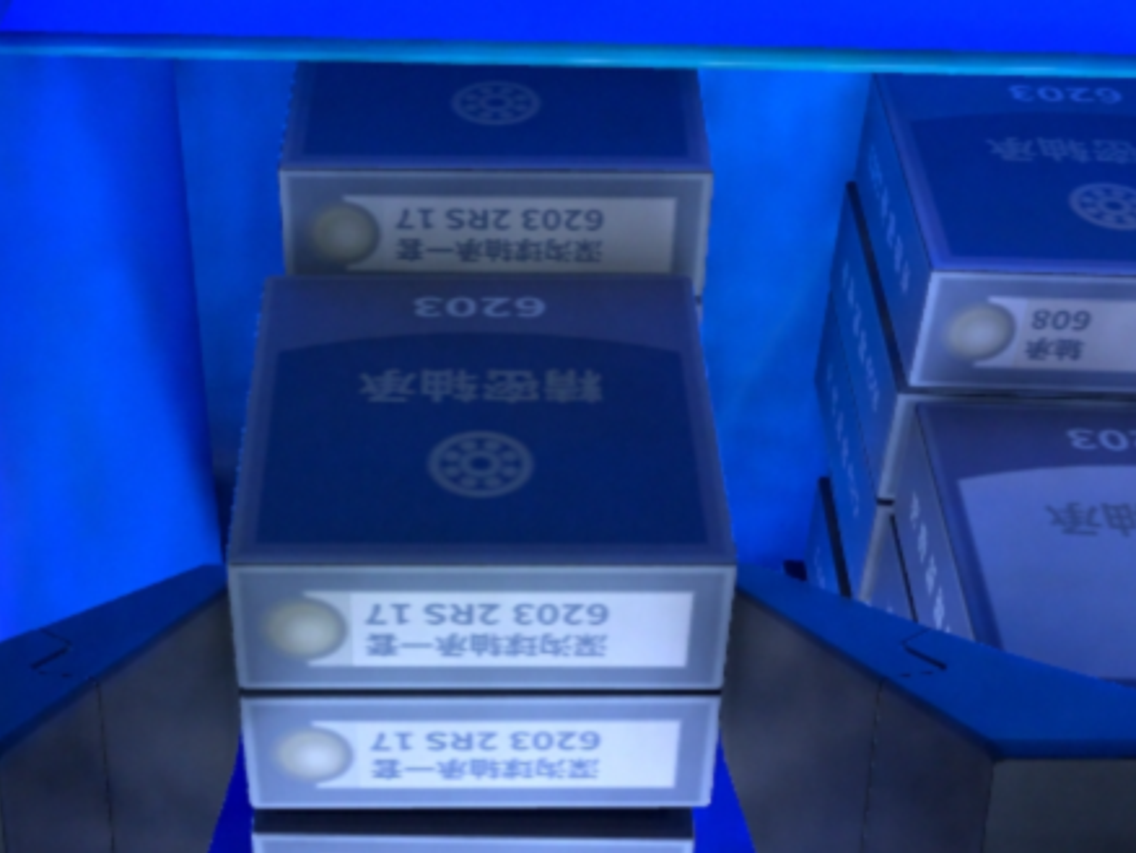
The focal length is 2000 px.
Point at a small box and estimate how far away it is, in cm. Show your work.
Location: (418, 444)
Endpoints: (236, 482), (726, 482)
Size in the image = 726 - 236 = 490 px
Real size: about 4.5 cm
Distance = focal length * real size / size in the image = 2000 * 4.5 / 490 = 18.4 cm
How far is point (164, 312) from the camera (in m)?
0.253
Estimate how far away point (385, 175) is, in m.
0.206
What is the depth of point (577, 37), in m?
0.175
